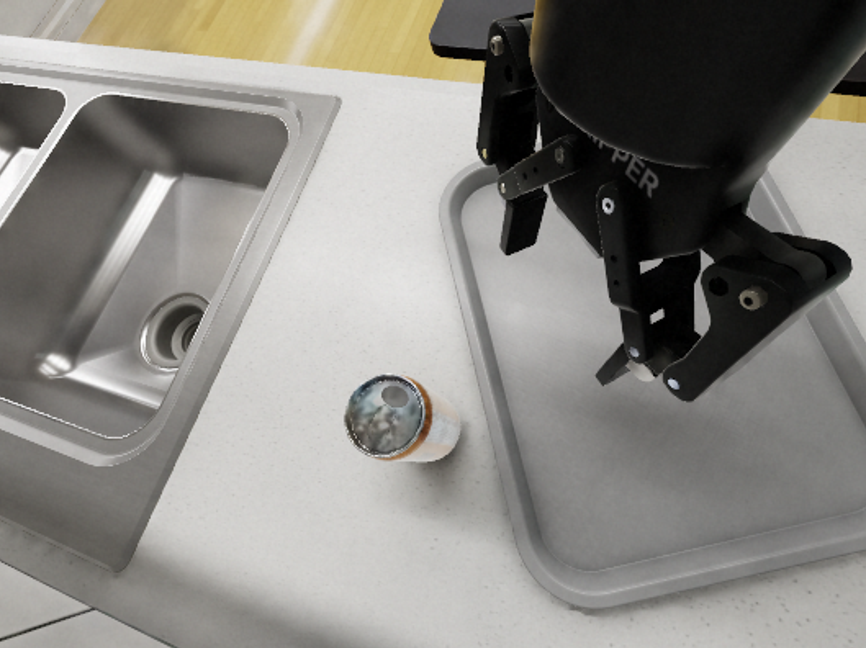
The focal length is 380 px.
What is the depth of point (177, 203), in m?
0.626
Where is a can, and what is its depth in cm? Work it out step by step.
Location: (390, 424)
Endpoints: (401, 375), (401, 461)
Apparent size = 461 − 375 = 86 px
True size ≈ 5.5 cm
Distance = focal length × true size / apparent size = 380 × 5.5 / 86 = 24.3 cm
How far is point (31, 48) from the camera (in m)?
0.587
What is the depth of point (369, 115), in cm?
45.5
